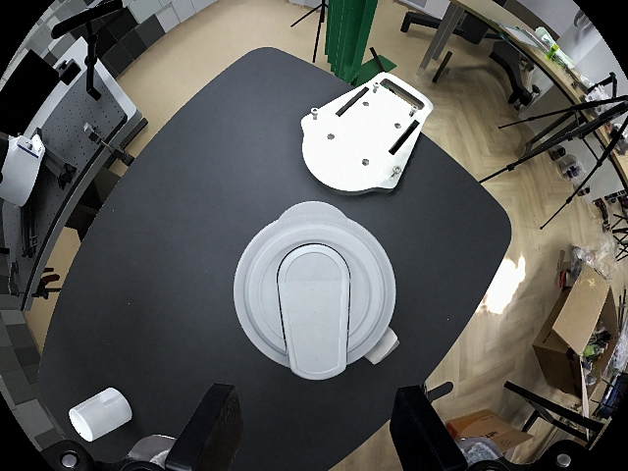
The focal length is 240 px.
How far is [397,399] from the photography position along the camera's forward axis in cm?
6.1

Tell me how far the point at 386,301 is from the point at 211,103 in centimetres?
48.2

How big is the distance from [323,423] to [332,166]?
1.364ft

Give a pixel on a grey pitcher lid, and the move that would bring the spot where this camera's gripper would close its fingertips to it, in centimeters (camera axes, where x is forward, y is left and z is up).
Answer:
(336, 282), offset (4.9, -1.0, 3.4)

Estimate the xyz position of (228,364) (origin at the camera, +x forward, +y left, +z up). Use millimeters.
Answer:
(330, 137, -205)

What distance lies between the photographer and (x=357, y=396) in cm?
32.0

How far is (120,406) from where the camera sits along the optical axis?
0.282 m

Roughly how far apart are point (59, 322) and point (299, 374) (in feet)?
2.253

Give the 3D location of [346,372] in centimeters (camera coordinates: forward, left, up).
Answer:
(32.7, -5.0, -21.0)

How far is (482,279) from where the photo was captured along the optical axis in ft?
1.138

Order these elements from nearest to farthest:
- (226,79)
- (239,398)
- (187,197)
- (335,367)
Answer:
1. (335,367)
2. (239,398)
3. (187,197)
4. (226,79)

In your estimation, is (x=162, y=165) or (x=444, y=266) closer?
(x=444, y=266)

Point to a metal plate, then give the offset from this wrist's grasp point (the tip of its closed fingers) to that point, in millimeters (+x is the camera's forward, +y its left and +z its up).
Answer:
[337, 144], offset (296, -36, 201)

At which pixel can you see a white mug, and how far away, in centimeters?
(117, 409), 27.0 centimeters

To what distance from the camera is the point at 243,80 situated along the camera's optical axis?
1.360 ft

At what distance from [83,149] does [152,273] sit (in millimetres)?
348

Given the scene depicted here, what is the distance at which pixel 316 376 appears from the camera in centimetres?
10.9

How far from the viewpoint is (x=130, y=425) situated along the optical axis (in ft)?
0.979

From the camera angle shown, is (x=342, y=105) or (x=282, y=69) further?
(x=282, y=69)

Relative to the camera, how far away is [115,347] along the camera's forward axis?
32.9 centimetres
